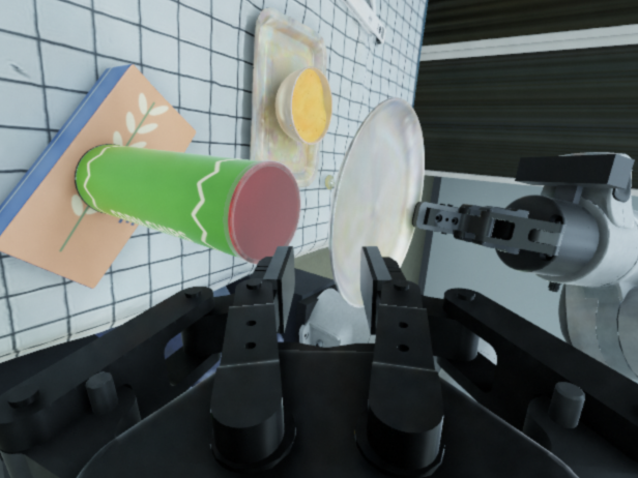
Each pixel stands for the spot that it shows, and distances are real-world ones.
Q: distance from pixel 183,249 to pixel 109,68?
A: 227 mm.
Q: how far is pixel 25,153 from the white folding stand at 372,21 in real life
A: 685 mm.
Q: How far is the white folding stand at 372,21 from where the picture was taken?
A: 736 mm.
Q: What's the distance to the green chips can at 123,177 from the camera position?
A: 262 mm.
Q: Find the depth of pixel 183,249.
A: 472 mm.
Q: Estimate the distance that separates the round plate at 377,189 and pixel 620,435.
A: 189 mm.
